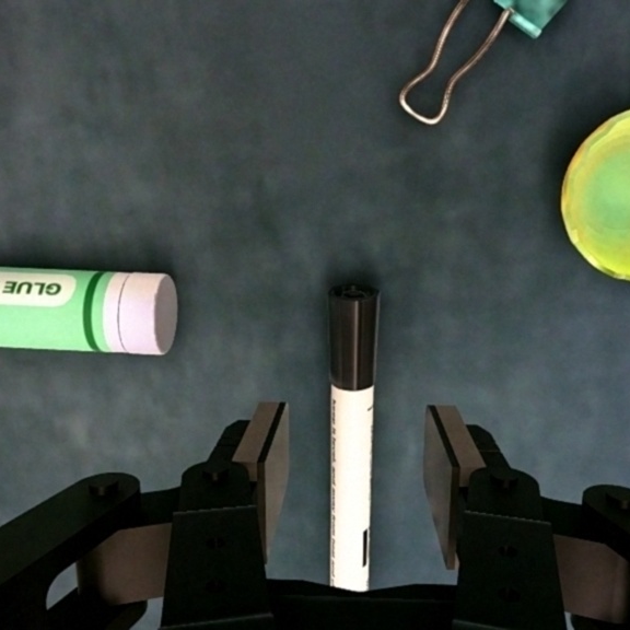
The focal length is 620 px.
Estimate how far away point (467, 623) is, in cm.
6.4
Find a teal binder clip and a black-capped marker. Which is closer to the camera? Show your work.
Teal binder clip: at (536, 15), depth: about 16.6 cm
Black-capped marker: at (347, 560), depth: about 22.0 cm
Compare the depths: 16.6 < 22.0
Closer: teal binder clip
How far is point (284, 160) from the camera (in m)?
0.186
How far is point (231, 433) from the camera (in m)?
0.142
